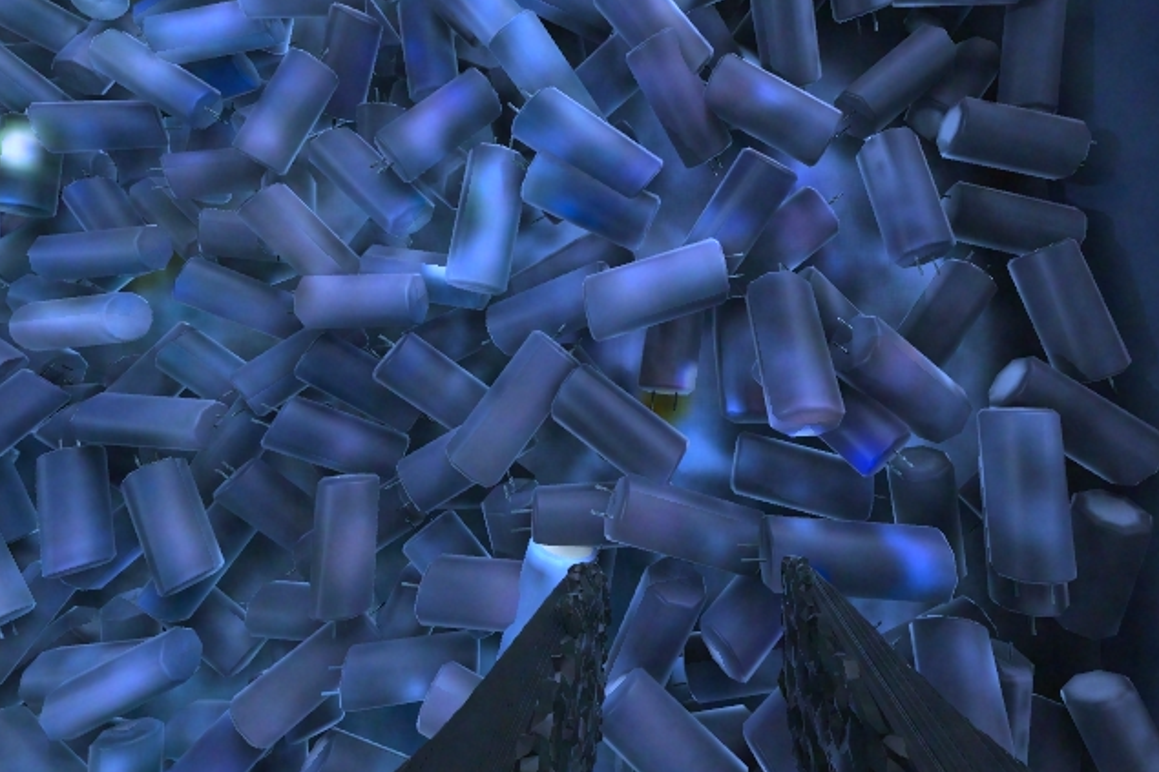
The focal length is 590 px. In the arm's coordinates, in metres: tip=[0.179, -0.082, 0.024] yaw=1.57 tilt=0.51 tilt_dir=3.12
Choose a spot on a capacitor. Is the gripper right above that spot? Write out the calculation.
Capacitor: at (83, 312)
Spot straight below the gripper: (685, 559)
Gap right in the picture ≈ -0.143 m
Gap up in the picture ≈ 0.050 m
Picture right, in the arm's axes = (cos(yaw), sin(yaw)) = (cos(1.57), sin(1.57)) = (0.001, 1.000)
Picture up, in the arm's axes = (-sin(yaw), cos(yaw)) = (-1.000, 0.001)
Move = gap right * picture right + gap up * picture up = -0.143 * (0.001, 1.000) + 0.050 * (-1.000, 0.001) = (-0.050, -0.143) m
Goal = tip + move = (0.179, -0.082) + (-0.050, -0.143) = (0.129, -0.225) m
Distance to move = sqrt((-0.050)^2 + (-0.143)^2) = 0.151 m
Lined up (within 0.02 m)? 0.151 >= 0.02, so no
